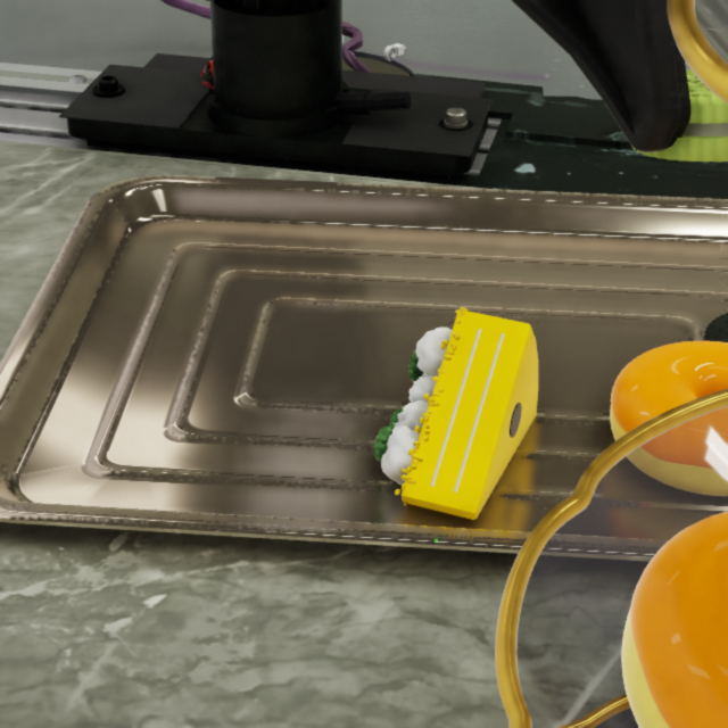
[request] Do you know how wide the yellow cake slice at pixel (451,375) is (metres)?
[reply] 0.043 m.
[request] How long is the yellow cake slice at pixel (451,375) (metres)?
[reply] 0.069 m.
[request] Estimate the distance between the camera and the yellow cake slice at pixel (451,375). Give it in metres.
[reply] 0.527 m.
